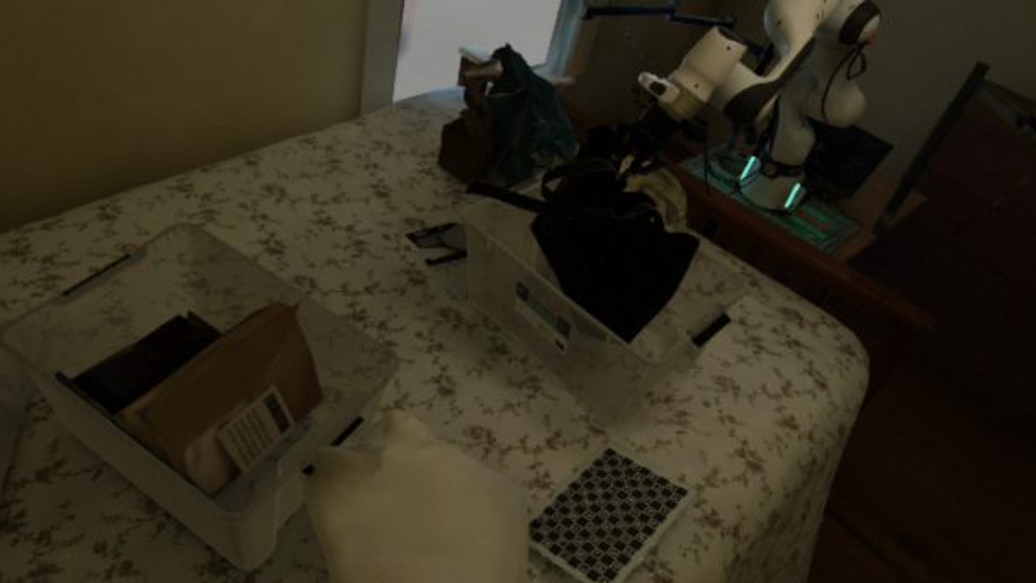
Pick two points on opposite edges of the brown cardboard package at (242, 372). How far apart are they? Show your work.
True size: about 31.1 cm
Opposite edges: (175, 467), (290, 305)
Size in the image = sqrt((290 - 175)^2 + (467 - 305)^2) = 199 px
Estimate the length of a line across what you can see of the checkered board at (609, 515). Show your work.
True size: about 20.0 cm
Opposite edges: (568, 481), (650, 549)
Size in the image = sqrt((650 - 568)^2 + (549 - 481)^2) = 107 px
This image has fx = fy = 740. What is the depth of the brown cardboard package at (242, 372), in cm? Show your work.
Distance = focal length * true size / size in the image = 740 * 31.1 / 199 = 115.6 cm
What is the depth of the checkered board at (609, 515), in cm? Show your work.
Distance = focal length * true size / size in the image = 740 * 20.0 / 107 = 138.3 cm
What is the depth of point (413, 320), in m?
1.70
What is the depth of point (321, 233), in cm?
188.4
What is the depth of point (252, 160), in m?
2.08
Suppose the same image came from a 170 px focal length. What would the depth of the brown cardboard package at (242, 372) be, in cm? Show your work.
Distance = focal length * true size / size in the image = 170 * 31.1 / 199 = 26.6 cm
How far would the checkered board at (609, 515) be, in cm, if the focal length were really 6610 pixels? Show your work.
Distance = focal length * true size / size in the image = 6610 * 20.0 / 107 = 1235.5 cm
